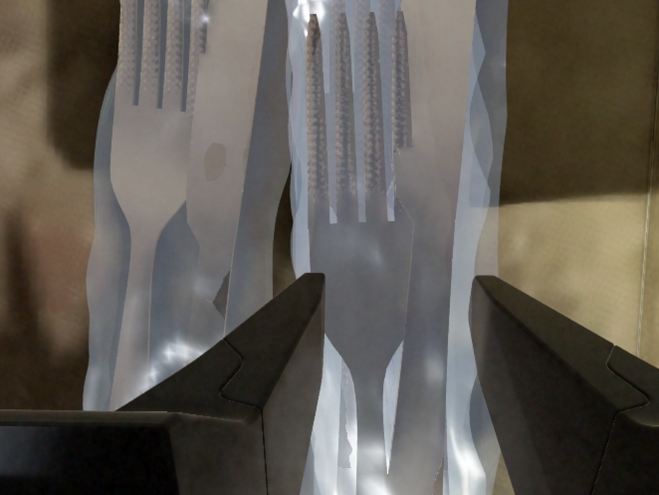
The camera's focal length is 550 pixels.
**Question:** Pixel (523, 13) vs pixel (294, 293): is the first one farther from the camera?
(a) Yes
(b) No
**Answer:** a

**Question:** Can you tell how far pixel (258, 316) is from the camera?
(a) 0.086 m
(b) 0.220 m
(c) 0.054 m
(d) 0.137 m
**Answer:** a

**Question:** Looking at this photo, what's the depth of pixel (512, 25)?
(a) 0.082 m
(b) 0.212 m
(c) 0.340 m
(d) 0.132 m
**Answer:** d

**Question:** Is pixel (633, 385) nearer to the camera than pixel (102, 465), or the other way round?
(a) pixel (633, 385)
(b) pixel (102, 465)
**Answer:** b

**Question:** Compute the depth of pixel (21, 216) in camera coordinates.
(a) 0.141 m
(b) 0.256 m
(c) 0.078 m
(d) 0.465 m
**Answer:** a

